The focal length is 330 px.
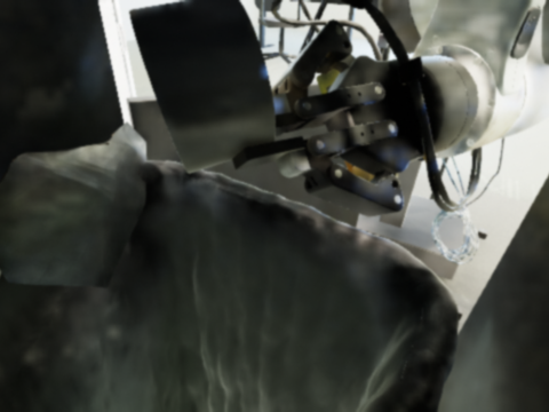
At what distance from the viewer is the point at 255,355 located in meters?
0.410

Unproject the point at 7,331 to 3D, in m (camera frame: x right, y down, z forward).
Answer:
(-0.230, 0.108, 0.292)

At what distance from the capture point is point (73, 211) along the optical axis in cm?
28.5

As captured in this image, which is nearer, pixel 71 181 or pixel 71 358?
pixel 71 181

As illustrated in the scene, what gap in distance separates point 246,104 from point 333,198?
0.086 metres

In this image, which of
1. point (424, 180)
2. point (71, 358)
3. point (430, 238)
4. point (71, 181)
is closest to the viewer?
point (71, 181)

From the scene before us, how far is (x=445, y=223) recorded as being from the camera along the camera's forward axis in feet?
3.931

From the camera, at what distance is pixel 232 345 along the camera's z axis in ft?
1.406

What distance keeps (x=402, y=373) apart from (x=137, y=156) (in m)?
0.317

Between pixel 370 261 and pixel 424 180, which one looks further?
pixel 424 180

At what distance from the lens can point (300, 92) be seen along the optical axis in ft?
0.633

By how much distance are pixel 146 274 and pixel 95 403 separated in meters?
0.161

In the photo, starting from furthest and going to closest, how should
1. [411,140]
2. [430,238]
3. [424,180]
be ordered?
[424,180] → [430,238] → [411,140]

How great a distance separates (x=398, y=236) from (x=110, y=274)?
1.013 metres

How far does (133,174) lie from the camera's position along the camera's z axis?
34.8 cm

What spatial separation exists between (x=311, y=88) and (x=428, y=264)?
32.25 inches

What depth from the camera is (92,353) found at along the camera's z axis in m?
0.365

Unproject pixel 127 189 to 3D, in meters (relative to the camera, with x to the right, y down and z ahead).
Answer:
(-0.145, -0.017, 0.332)

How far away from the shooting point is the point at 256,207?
1.010 ft

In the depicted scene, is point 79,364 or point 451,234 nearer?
point 79,364

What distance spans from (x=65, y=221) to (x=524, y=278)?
1.078ft

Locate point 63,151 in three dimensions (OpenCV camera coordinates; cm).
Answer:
(-19.9, -5.2, 31.9)

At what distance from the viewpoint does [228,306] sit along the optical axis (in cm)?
40.1
